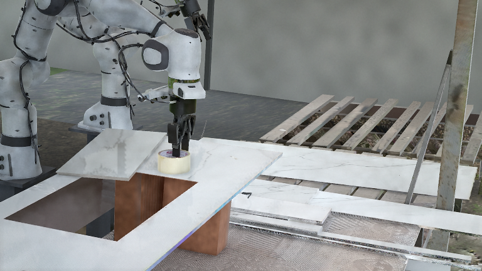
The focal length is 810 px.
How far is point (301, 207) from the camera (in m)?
2.78
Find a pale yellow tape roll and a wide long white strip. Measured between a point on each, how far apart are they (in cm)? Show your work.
Pale yellow tape roll: at (178, 166), depth ≈ 225.2 cm
Wide long white strip: at (329, 237), depth ≈ 260.2 cm
Difference in the image plane ≈ 51.5 cm
Depth difference = 260.2 - 225.2 = 35.0 cm
Total distance = √(difference in the image plane² + depth difference²) = √(51.5² + 35.0²) = 62.3 cm
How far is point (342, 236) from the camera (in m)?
2.61
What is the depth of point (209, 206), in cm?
202.3
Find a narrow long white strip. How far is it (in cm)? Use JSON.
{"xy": [230, 224], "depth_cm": 267.0}
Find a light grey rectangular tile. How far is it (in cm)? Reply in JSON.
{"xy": [107, 147], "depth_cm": 245.6}
